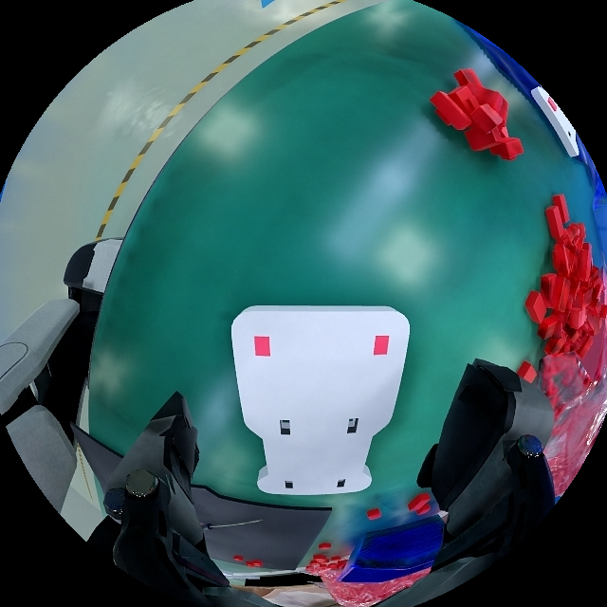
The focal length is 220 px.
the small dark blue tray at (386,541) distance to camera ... 12.7 cm
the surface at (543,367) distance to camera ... 9.3 cm
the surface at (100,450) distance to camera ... 11.6 cm
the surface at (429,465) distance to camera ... 6.8 cm
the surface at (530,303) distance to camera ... 8.5 cm
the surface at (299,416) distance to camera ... 9.1 cm
